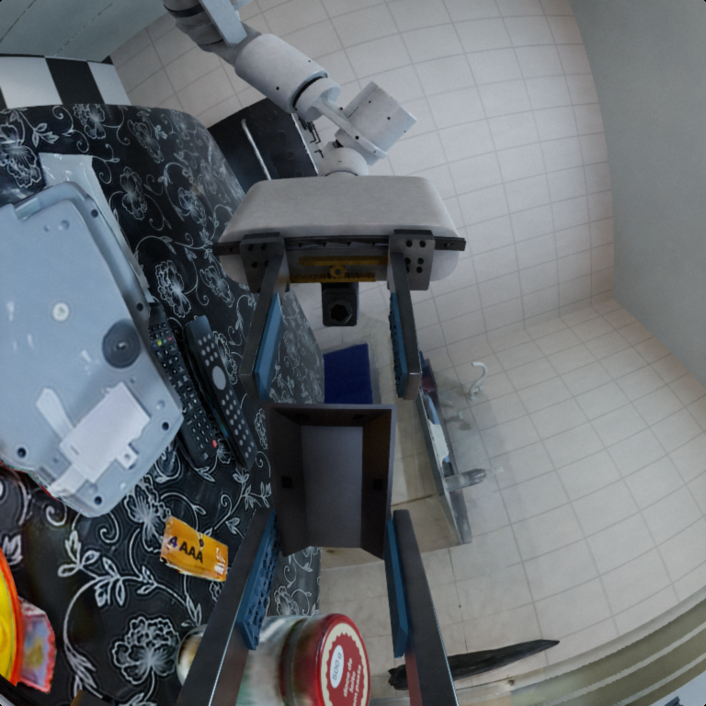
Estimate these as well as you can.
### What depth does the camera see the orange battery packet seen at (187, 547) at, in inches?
Approx. 9.5 in.

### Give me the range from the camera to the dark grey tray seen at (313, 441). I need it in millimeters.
Approx. 114 mm.

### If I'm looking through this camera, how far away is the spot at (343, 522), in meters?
Approx. 0.121 m.

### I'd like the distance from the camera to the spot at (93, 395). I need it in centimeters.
Approx. 16.0 cm.

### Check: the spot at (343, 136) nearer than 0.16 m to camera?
No.

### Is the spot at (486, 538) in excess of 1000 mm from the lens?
Yes.

